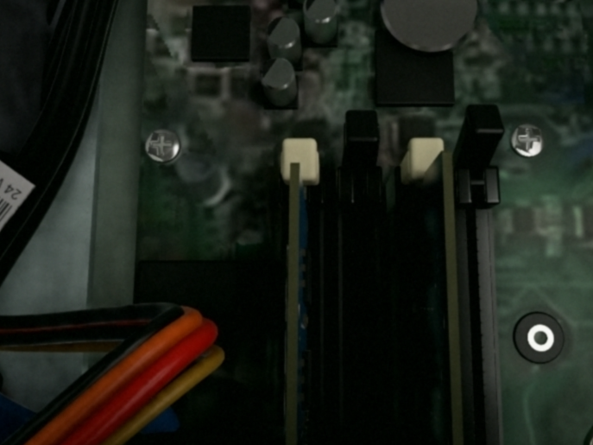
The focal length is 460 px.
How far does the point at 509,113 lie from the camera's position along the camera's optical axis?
9.3 cm

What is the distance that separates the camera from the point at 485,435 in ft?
0.25

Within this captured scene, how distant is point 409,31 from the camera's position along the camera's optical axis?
93 millimetres

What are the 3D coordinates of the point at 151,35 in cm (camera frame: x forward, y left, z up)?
(10.1, 3.0, 3.9)

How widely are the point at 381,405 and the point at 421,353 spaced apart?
15mm

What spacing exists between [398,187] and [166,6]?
6.4cm

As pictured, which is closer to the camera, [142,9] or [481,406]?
[481,406]

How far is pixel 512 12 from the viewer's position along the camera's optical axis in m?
0.10

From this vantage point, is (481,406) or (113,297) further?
(113,297)

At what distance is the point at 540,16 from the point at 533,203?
0.04m

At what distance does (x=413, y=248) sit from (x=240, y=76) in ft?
0.17

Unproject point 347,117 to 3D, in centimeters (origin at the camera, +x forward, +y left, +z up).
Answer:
(7.6, -0.9, 1.7)

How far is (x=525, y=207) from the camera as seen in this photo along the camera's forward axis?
0.294 feet

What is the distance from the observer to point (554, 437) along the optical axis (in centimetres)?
8.2

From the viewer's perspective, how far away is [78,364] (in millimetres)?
95

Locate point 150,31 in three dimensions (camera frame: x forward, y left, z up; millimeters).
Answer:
(101, 30, 40)

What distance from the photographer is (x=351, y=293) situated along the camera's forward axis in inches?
3.18

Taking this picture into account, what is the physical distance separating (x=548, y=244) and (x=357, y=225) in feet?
0.12

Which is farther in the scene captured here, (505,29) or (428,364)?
(505,29)

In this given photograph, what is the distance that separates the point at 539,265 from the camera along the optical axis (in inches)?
3.45

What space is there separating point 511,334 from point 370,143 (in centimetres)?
4.7
